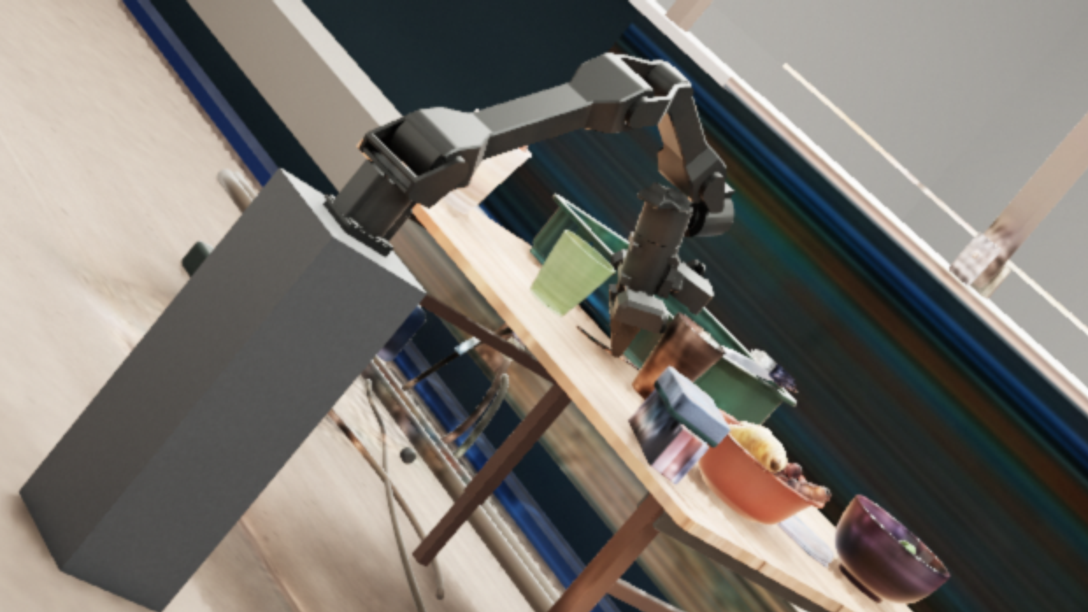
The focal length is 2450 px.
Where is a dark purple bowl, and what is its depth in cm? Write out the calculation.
Location: (911, 574)
Edges: (839, 521), (926, 597)
Span in the image = √((926 − 839)² + (597 − 521)²) = 116 px
Actual span ≈ 13.2 cm
Distance from the camera = focal length × actual span / span in the image = 2450 × 13.2 / 116 = 278.8 cm
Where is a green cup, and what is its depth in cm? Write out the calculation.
Location: (567, 272)
Edges: (548, 256), (587, 295)
Span in the image = √((587 − 548)² + (295 − 256)²) = 55 px
Actual span ≈ 6.6 cm
Distance from the camera = focal length × actual span / span in the image = 2450 × 6.6 / 55 = 294.0 cm
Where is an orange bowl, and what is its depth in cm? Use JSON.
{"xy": [720, 463], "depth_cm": 265.0}
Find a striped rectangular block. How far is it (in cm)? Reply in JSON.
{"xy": [657, 444], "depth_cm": 255.7}
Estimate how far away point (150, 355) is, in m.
2.511
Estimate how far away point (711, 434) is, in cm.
255.5
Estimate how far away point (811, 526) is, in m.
2.958
